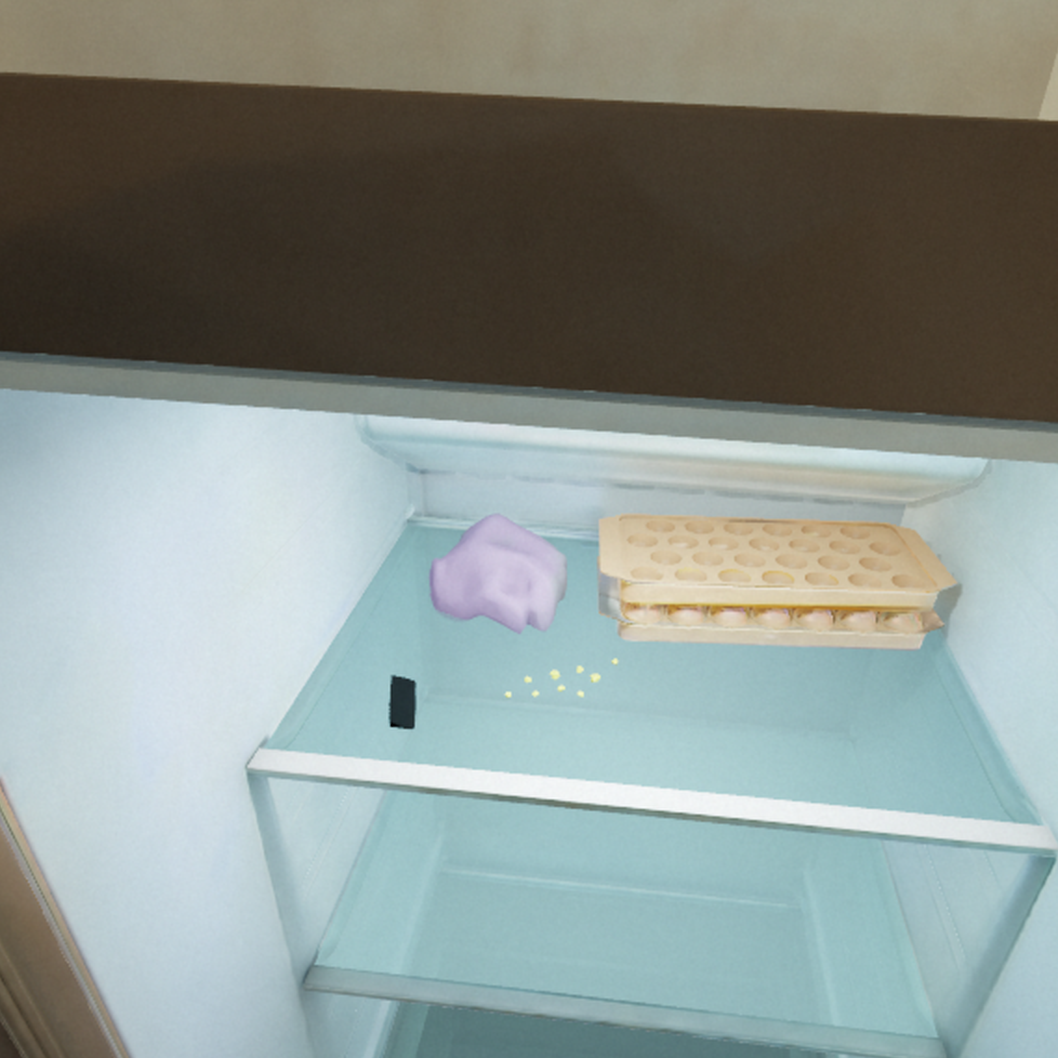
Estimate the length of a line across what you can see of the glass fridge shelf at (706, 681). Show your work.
Real span: about 44.1 cm
Opposite edges: (331, 643), (981, 710)
Span in pixels = sqrt((981 - 331)^2 + (710 - 643)^2) = 653 px
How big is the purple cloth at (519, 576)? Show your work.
Real span: about 9.4 cm
Opposite edges: (442, 556), (566, 588)
Span in pixels = sqrt((566 - 442)^2 + (588 - 556)^2) = 128 px
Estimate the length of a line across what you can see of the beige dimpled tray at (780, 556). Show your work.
Real span: about 25.1 cm
Opposite edges: (600, 557), (945, 568)
Span in pixels = sqrt((945 - 600)^2 + (568 - 557)^2) = 345 px
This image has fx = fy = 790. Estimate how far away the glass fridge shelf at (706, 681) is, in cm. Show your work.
Distance from the camera = focal length * real span / span in pixels = 790 * 44.1 / 653 = 53.4 cm
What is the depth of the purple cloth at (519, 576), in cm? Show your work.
Distance from the camera = focal length * real span / span in pixels = 790 * 9.4 / 128 = 58.0 cm
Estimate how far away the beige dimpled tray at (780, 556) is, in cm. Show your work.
Distance from the camera = focal length * real span / span in pixels = 790 * 25.1 / 345 = 57.5 cm
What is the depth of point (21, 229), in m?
0.177
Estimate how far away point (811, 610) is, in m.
0.565
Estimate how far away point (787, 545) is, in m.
0.607
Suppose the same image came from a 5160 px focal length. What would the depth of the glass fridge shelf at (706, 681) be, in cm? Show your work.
Distance from the camera = focal length * real span / span in pixels = 5160 * 44.1 / 653 = 348.5 cm
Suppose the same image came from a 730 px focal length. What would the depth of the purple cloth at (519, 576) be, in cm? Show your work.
Distance from the camera = focal length * real span / span in pixels = 730 * 9.4 / 128 = 53.6 cm
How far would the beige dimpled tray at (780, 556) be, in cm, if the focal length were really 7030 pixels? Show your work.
Distance from the camera = focal length * real span / span in pixels = 7030 * 25.1 / 345 = 511.5 cm
